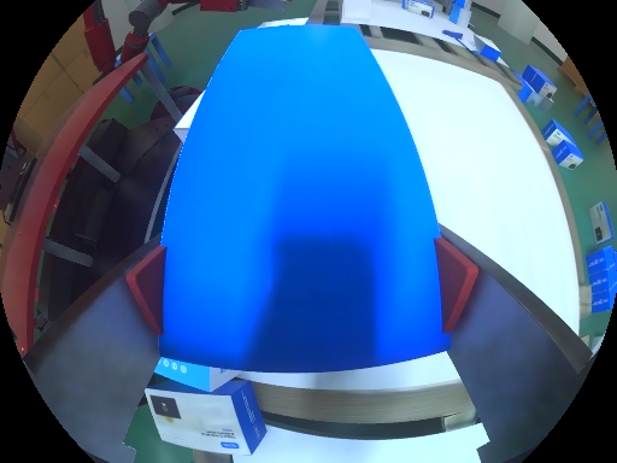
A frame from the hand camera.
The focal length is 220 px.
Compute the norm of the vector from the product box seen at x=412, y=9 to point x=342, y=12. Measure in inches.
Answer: 22.0 in
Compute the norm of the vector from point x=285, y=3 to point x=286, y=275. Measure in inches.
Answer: 18.5 in
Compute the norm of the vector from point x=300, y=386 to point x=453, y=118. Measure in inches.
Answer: 24.7 in
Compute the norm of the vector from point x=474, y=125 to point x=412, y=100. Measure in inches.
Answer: 6.8 in
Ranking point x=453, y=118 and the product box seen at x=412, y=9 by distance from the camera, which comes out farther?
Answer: The product box seen at x=412, y=9
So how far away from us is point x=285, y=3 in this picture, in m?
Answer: 0.235 m
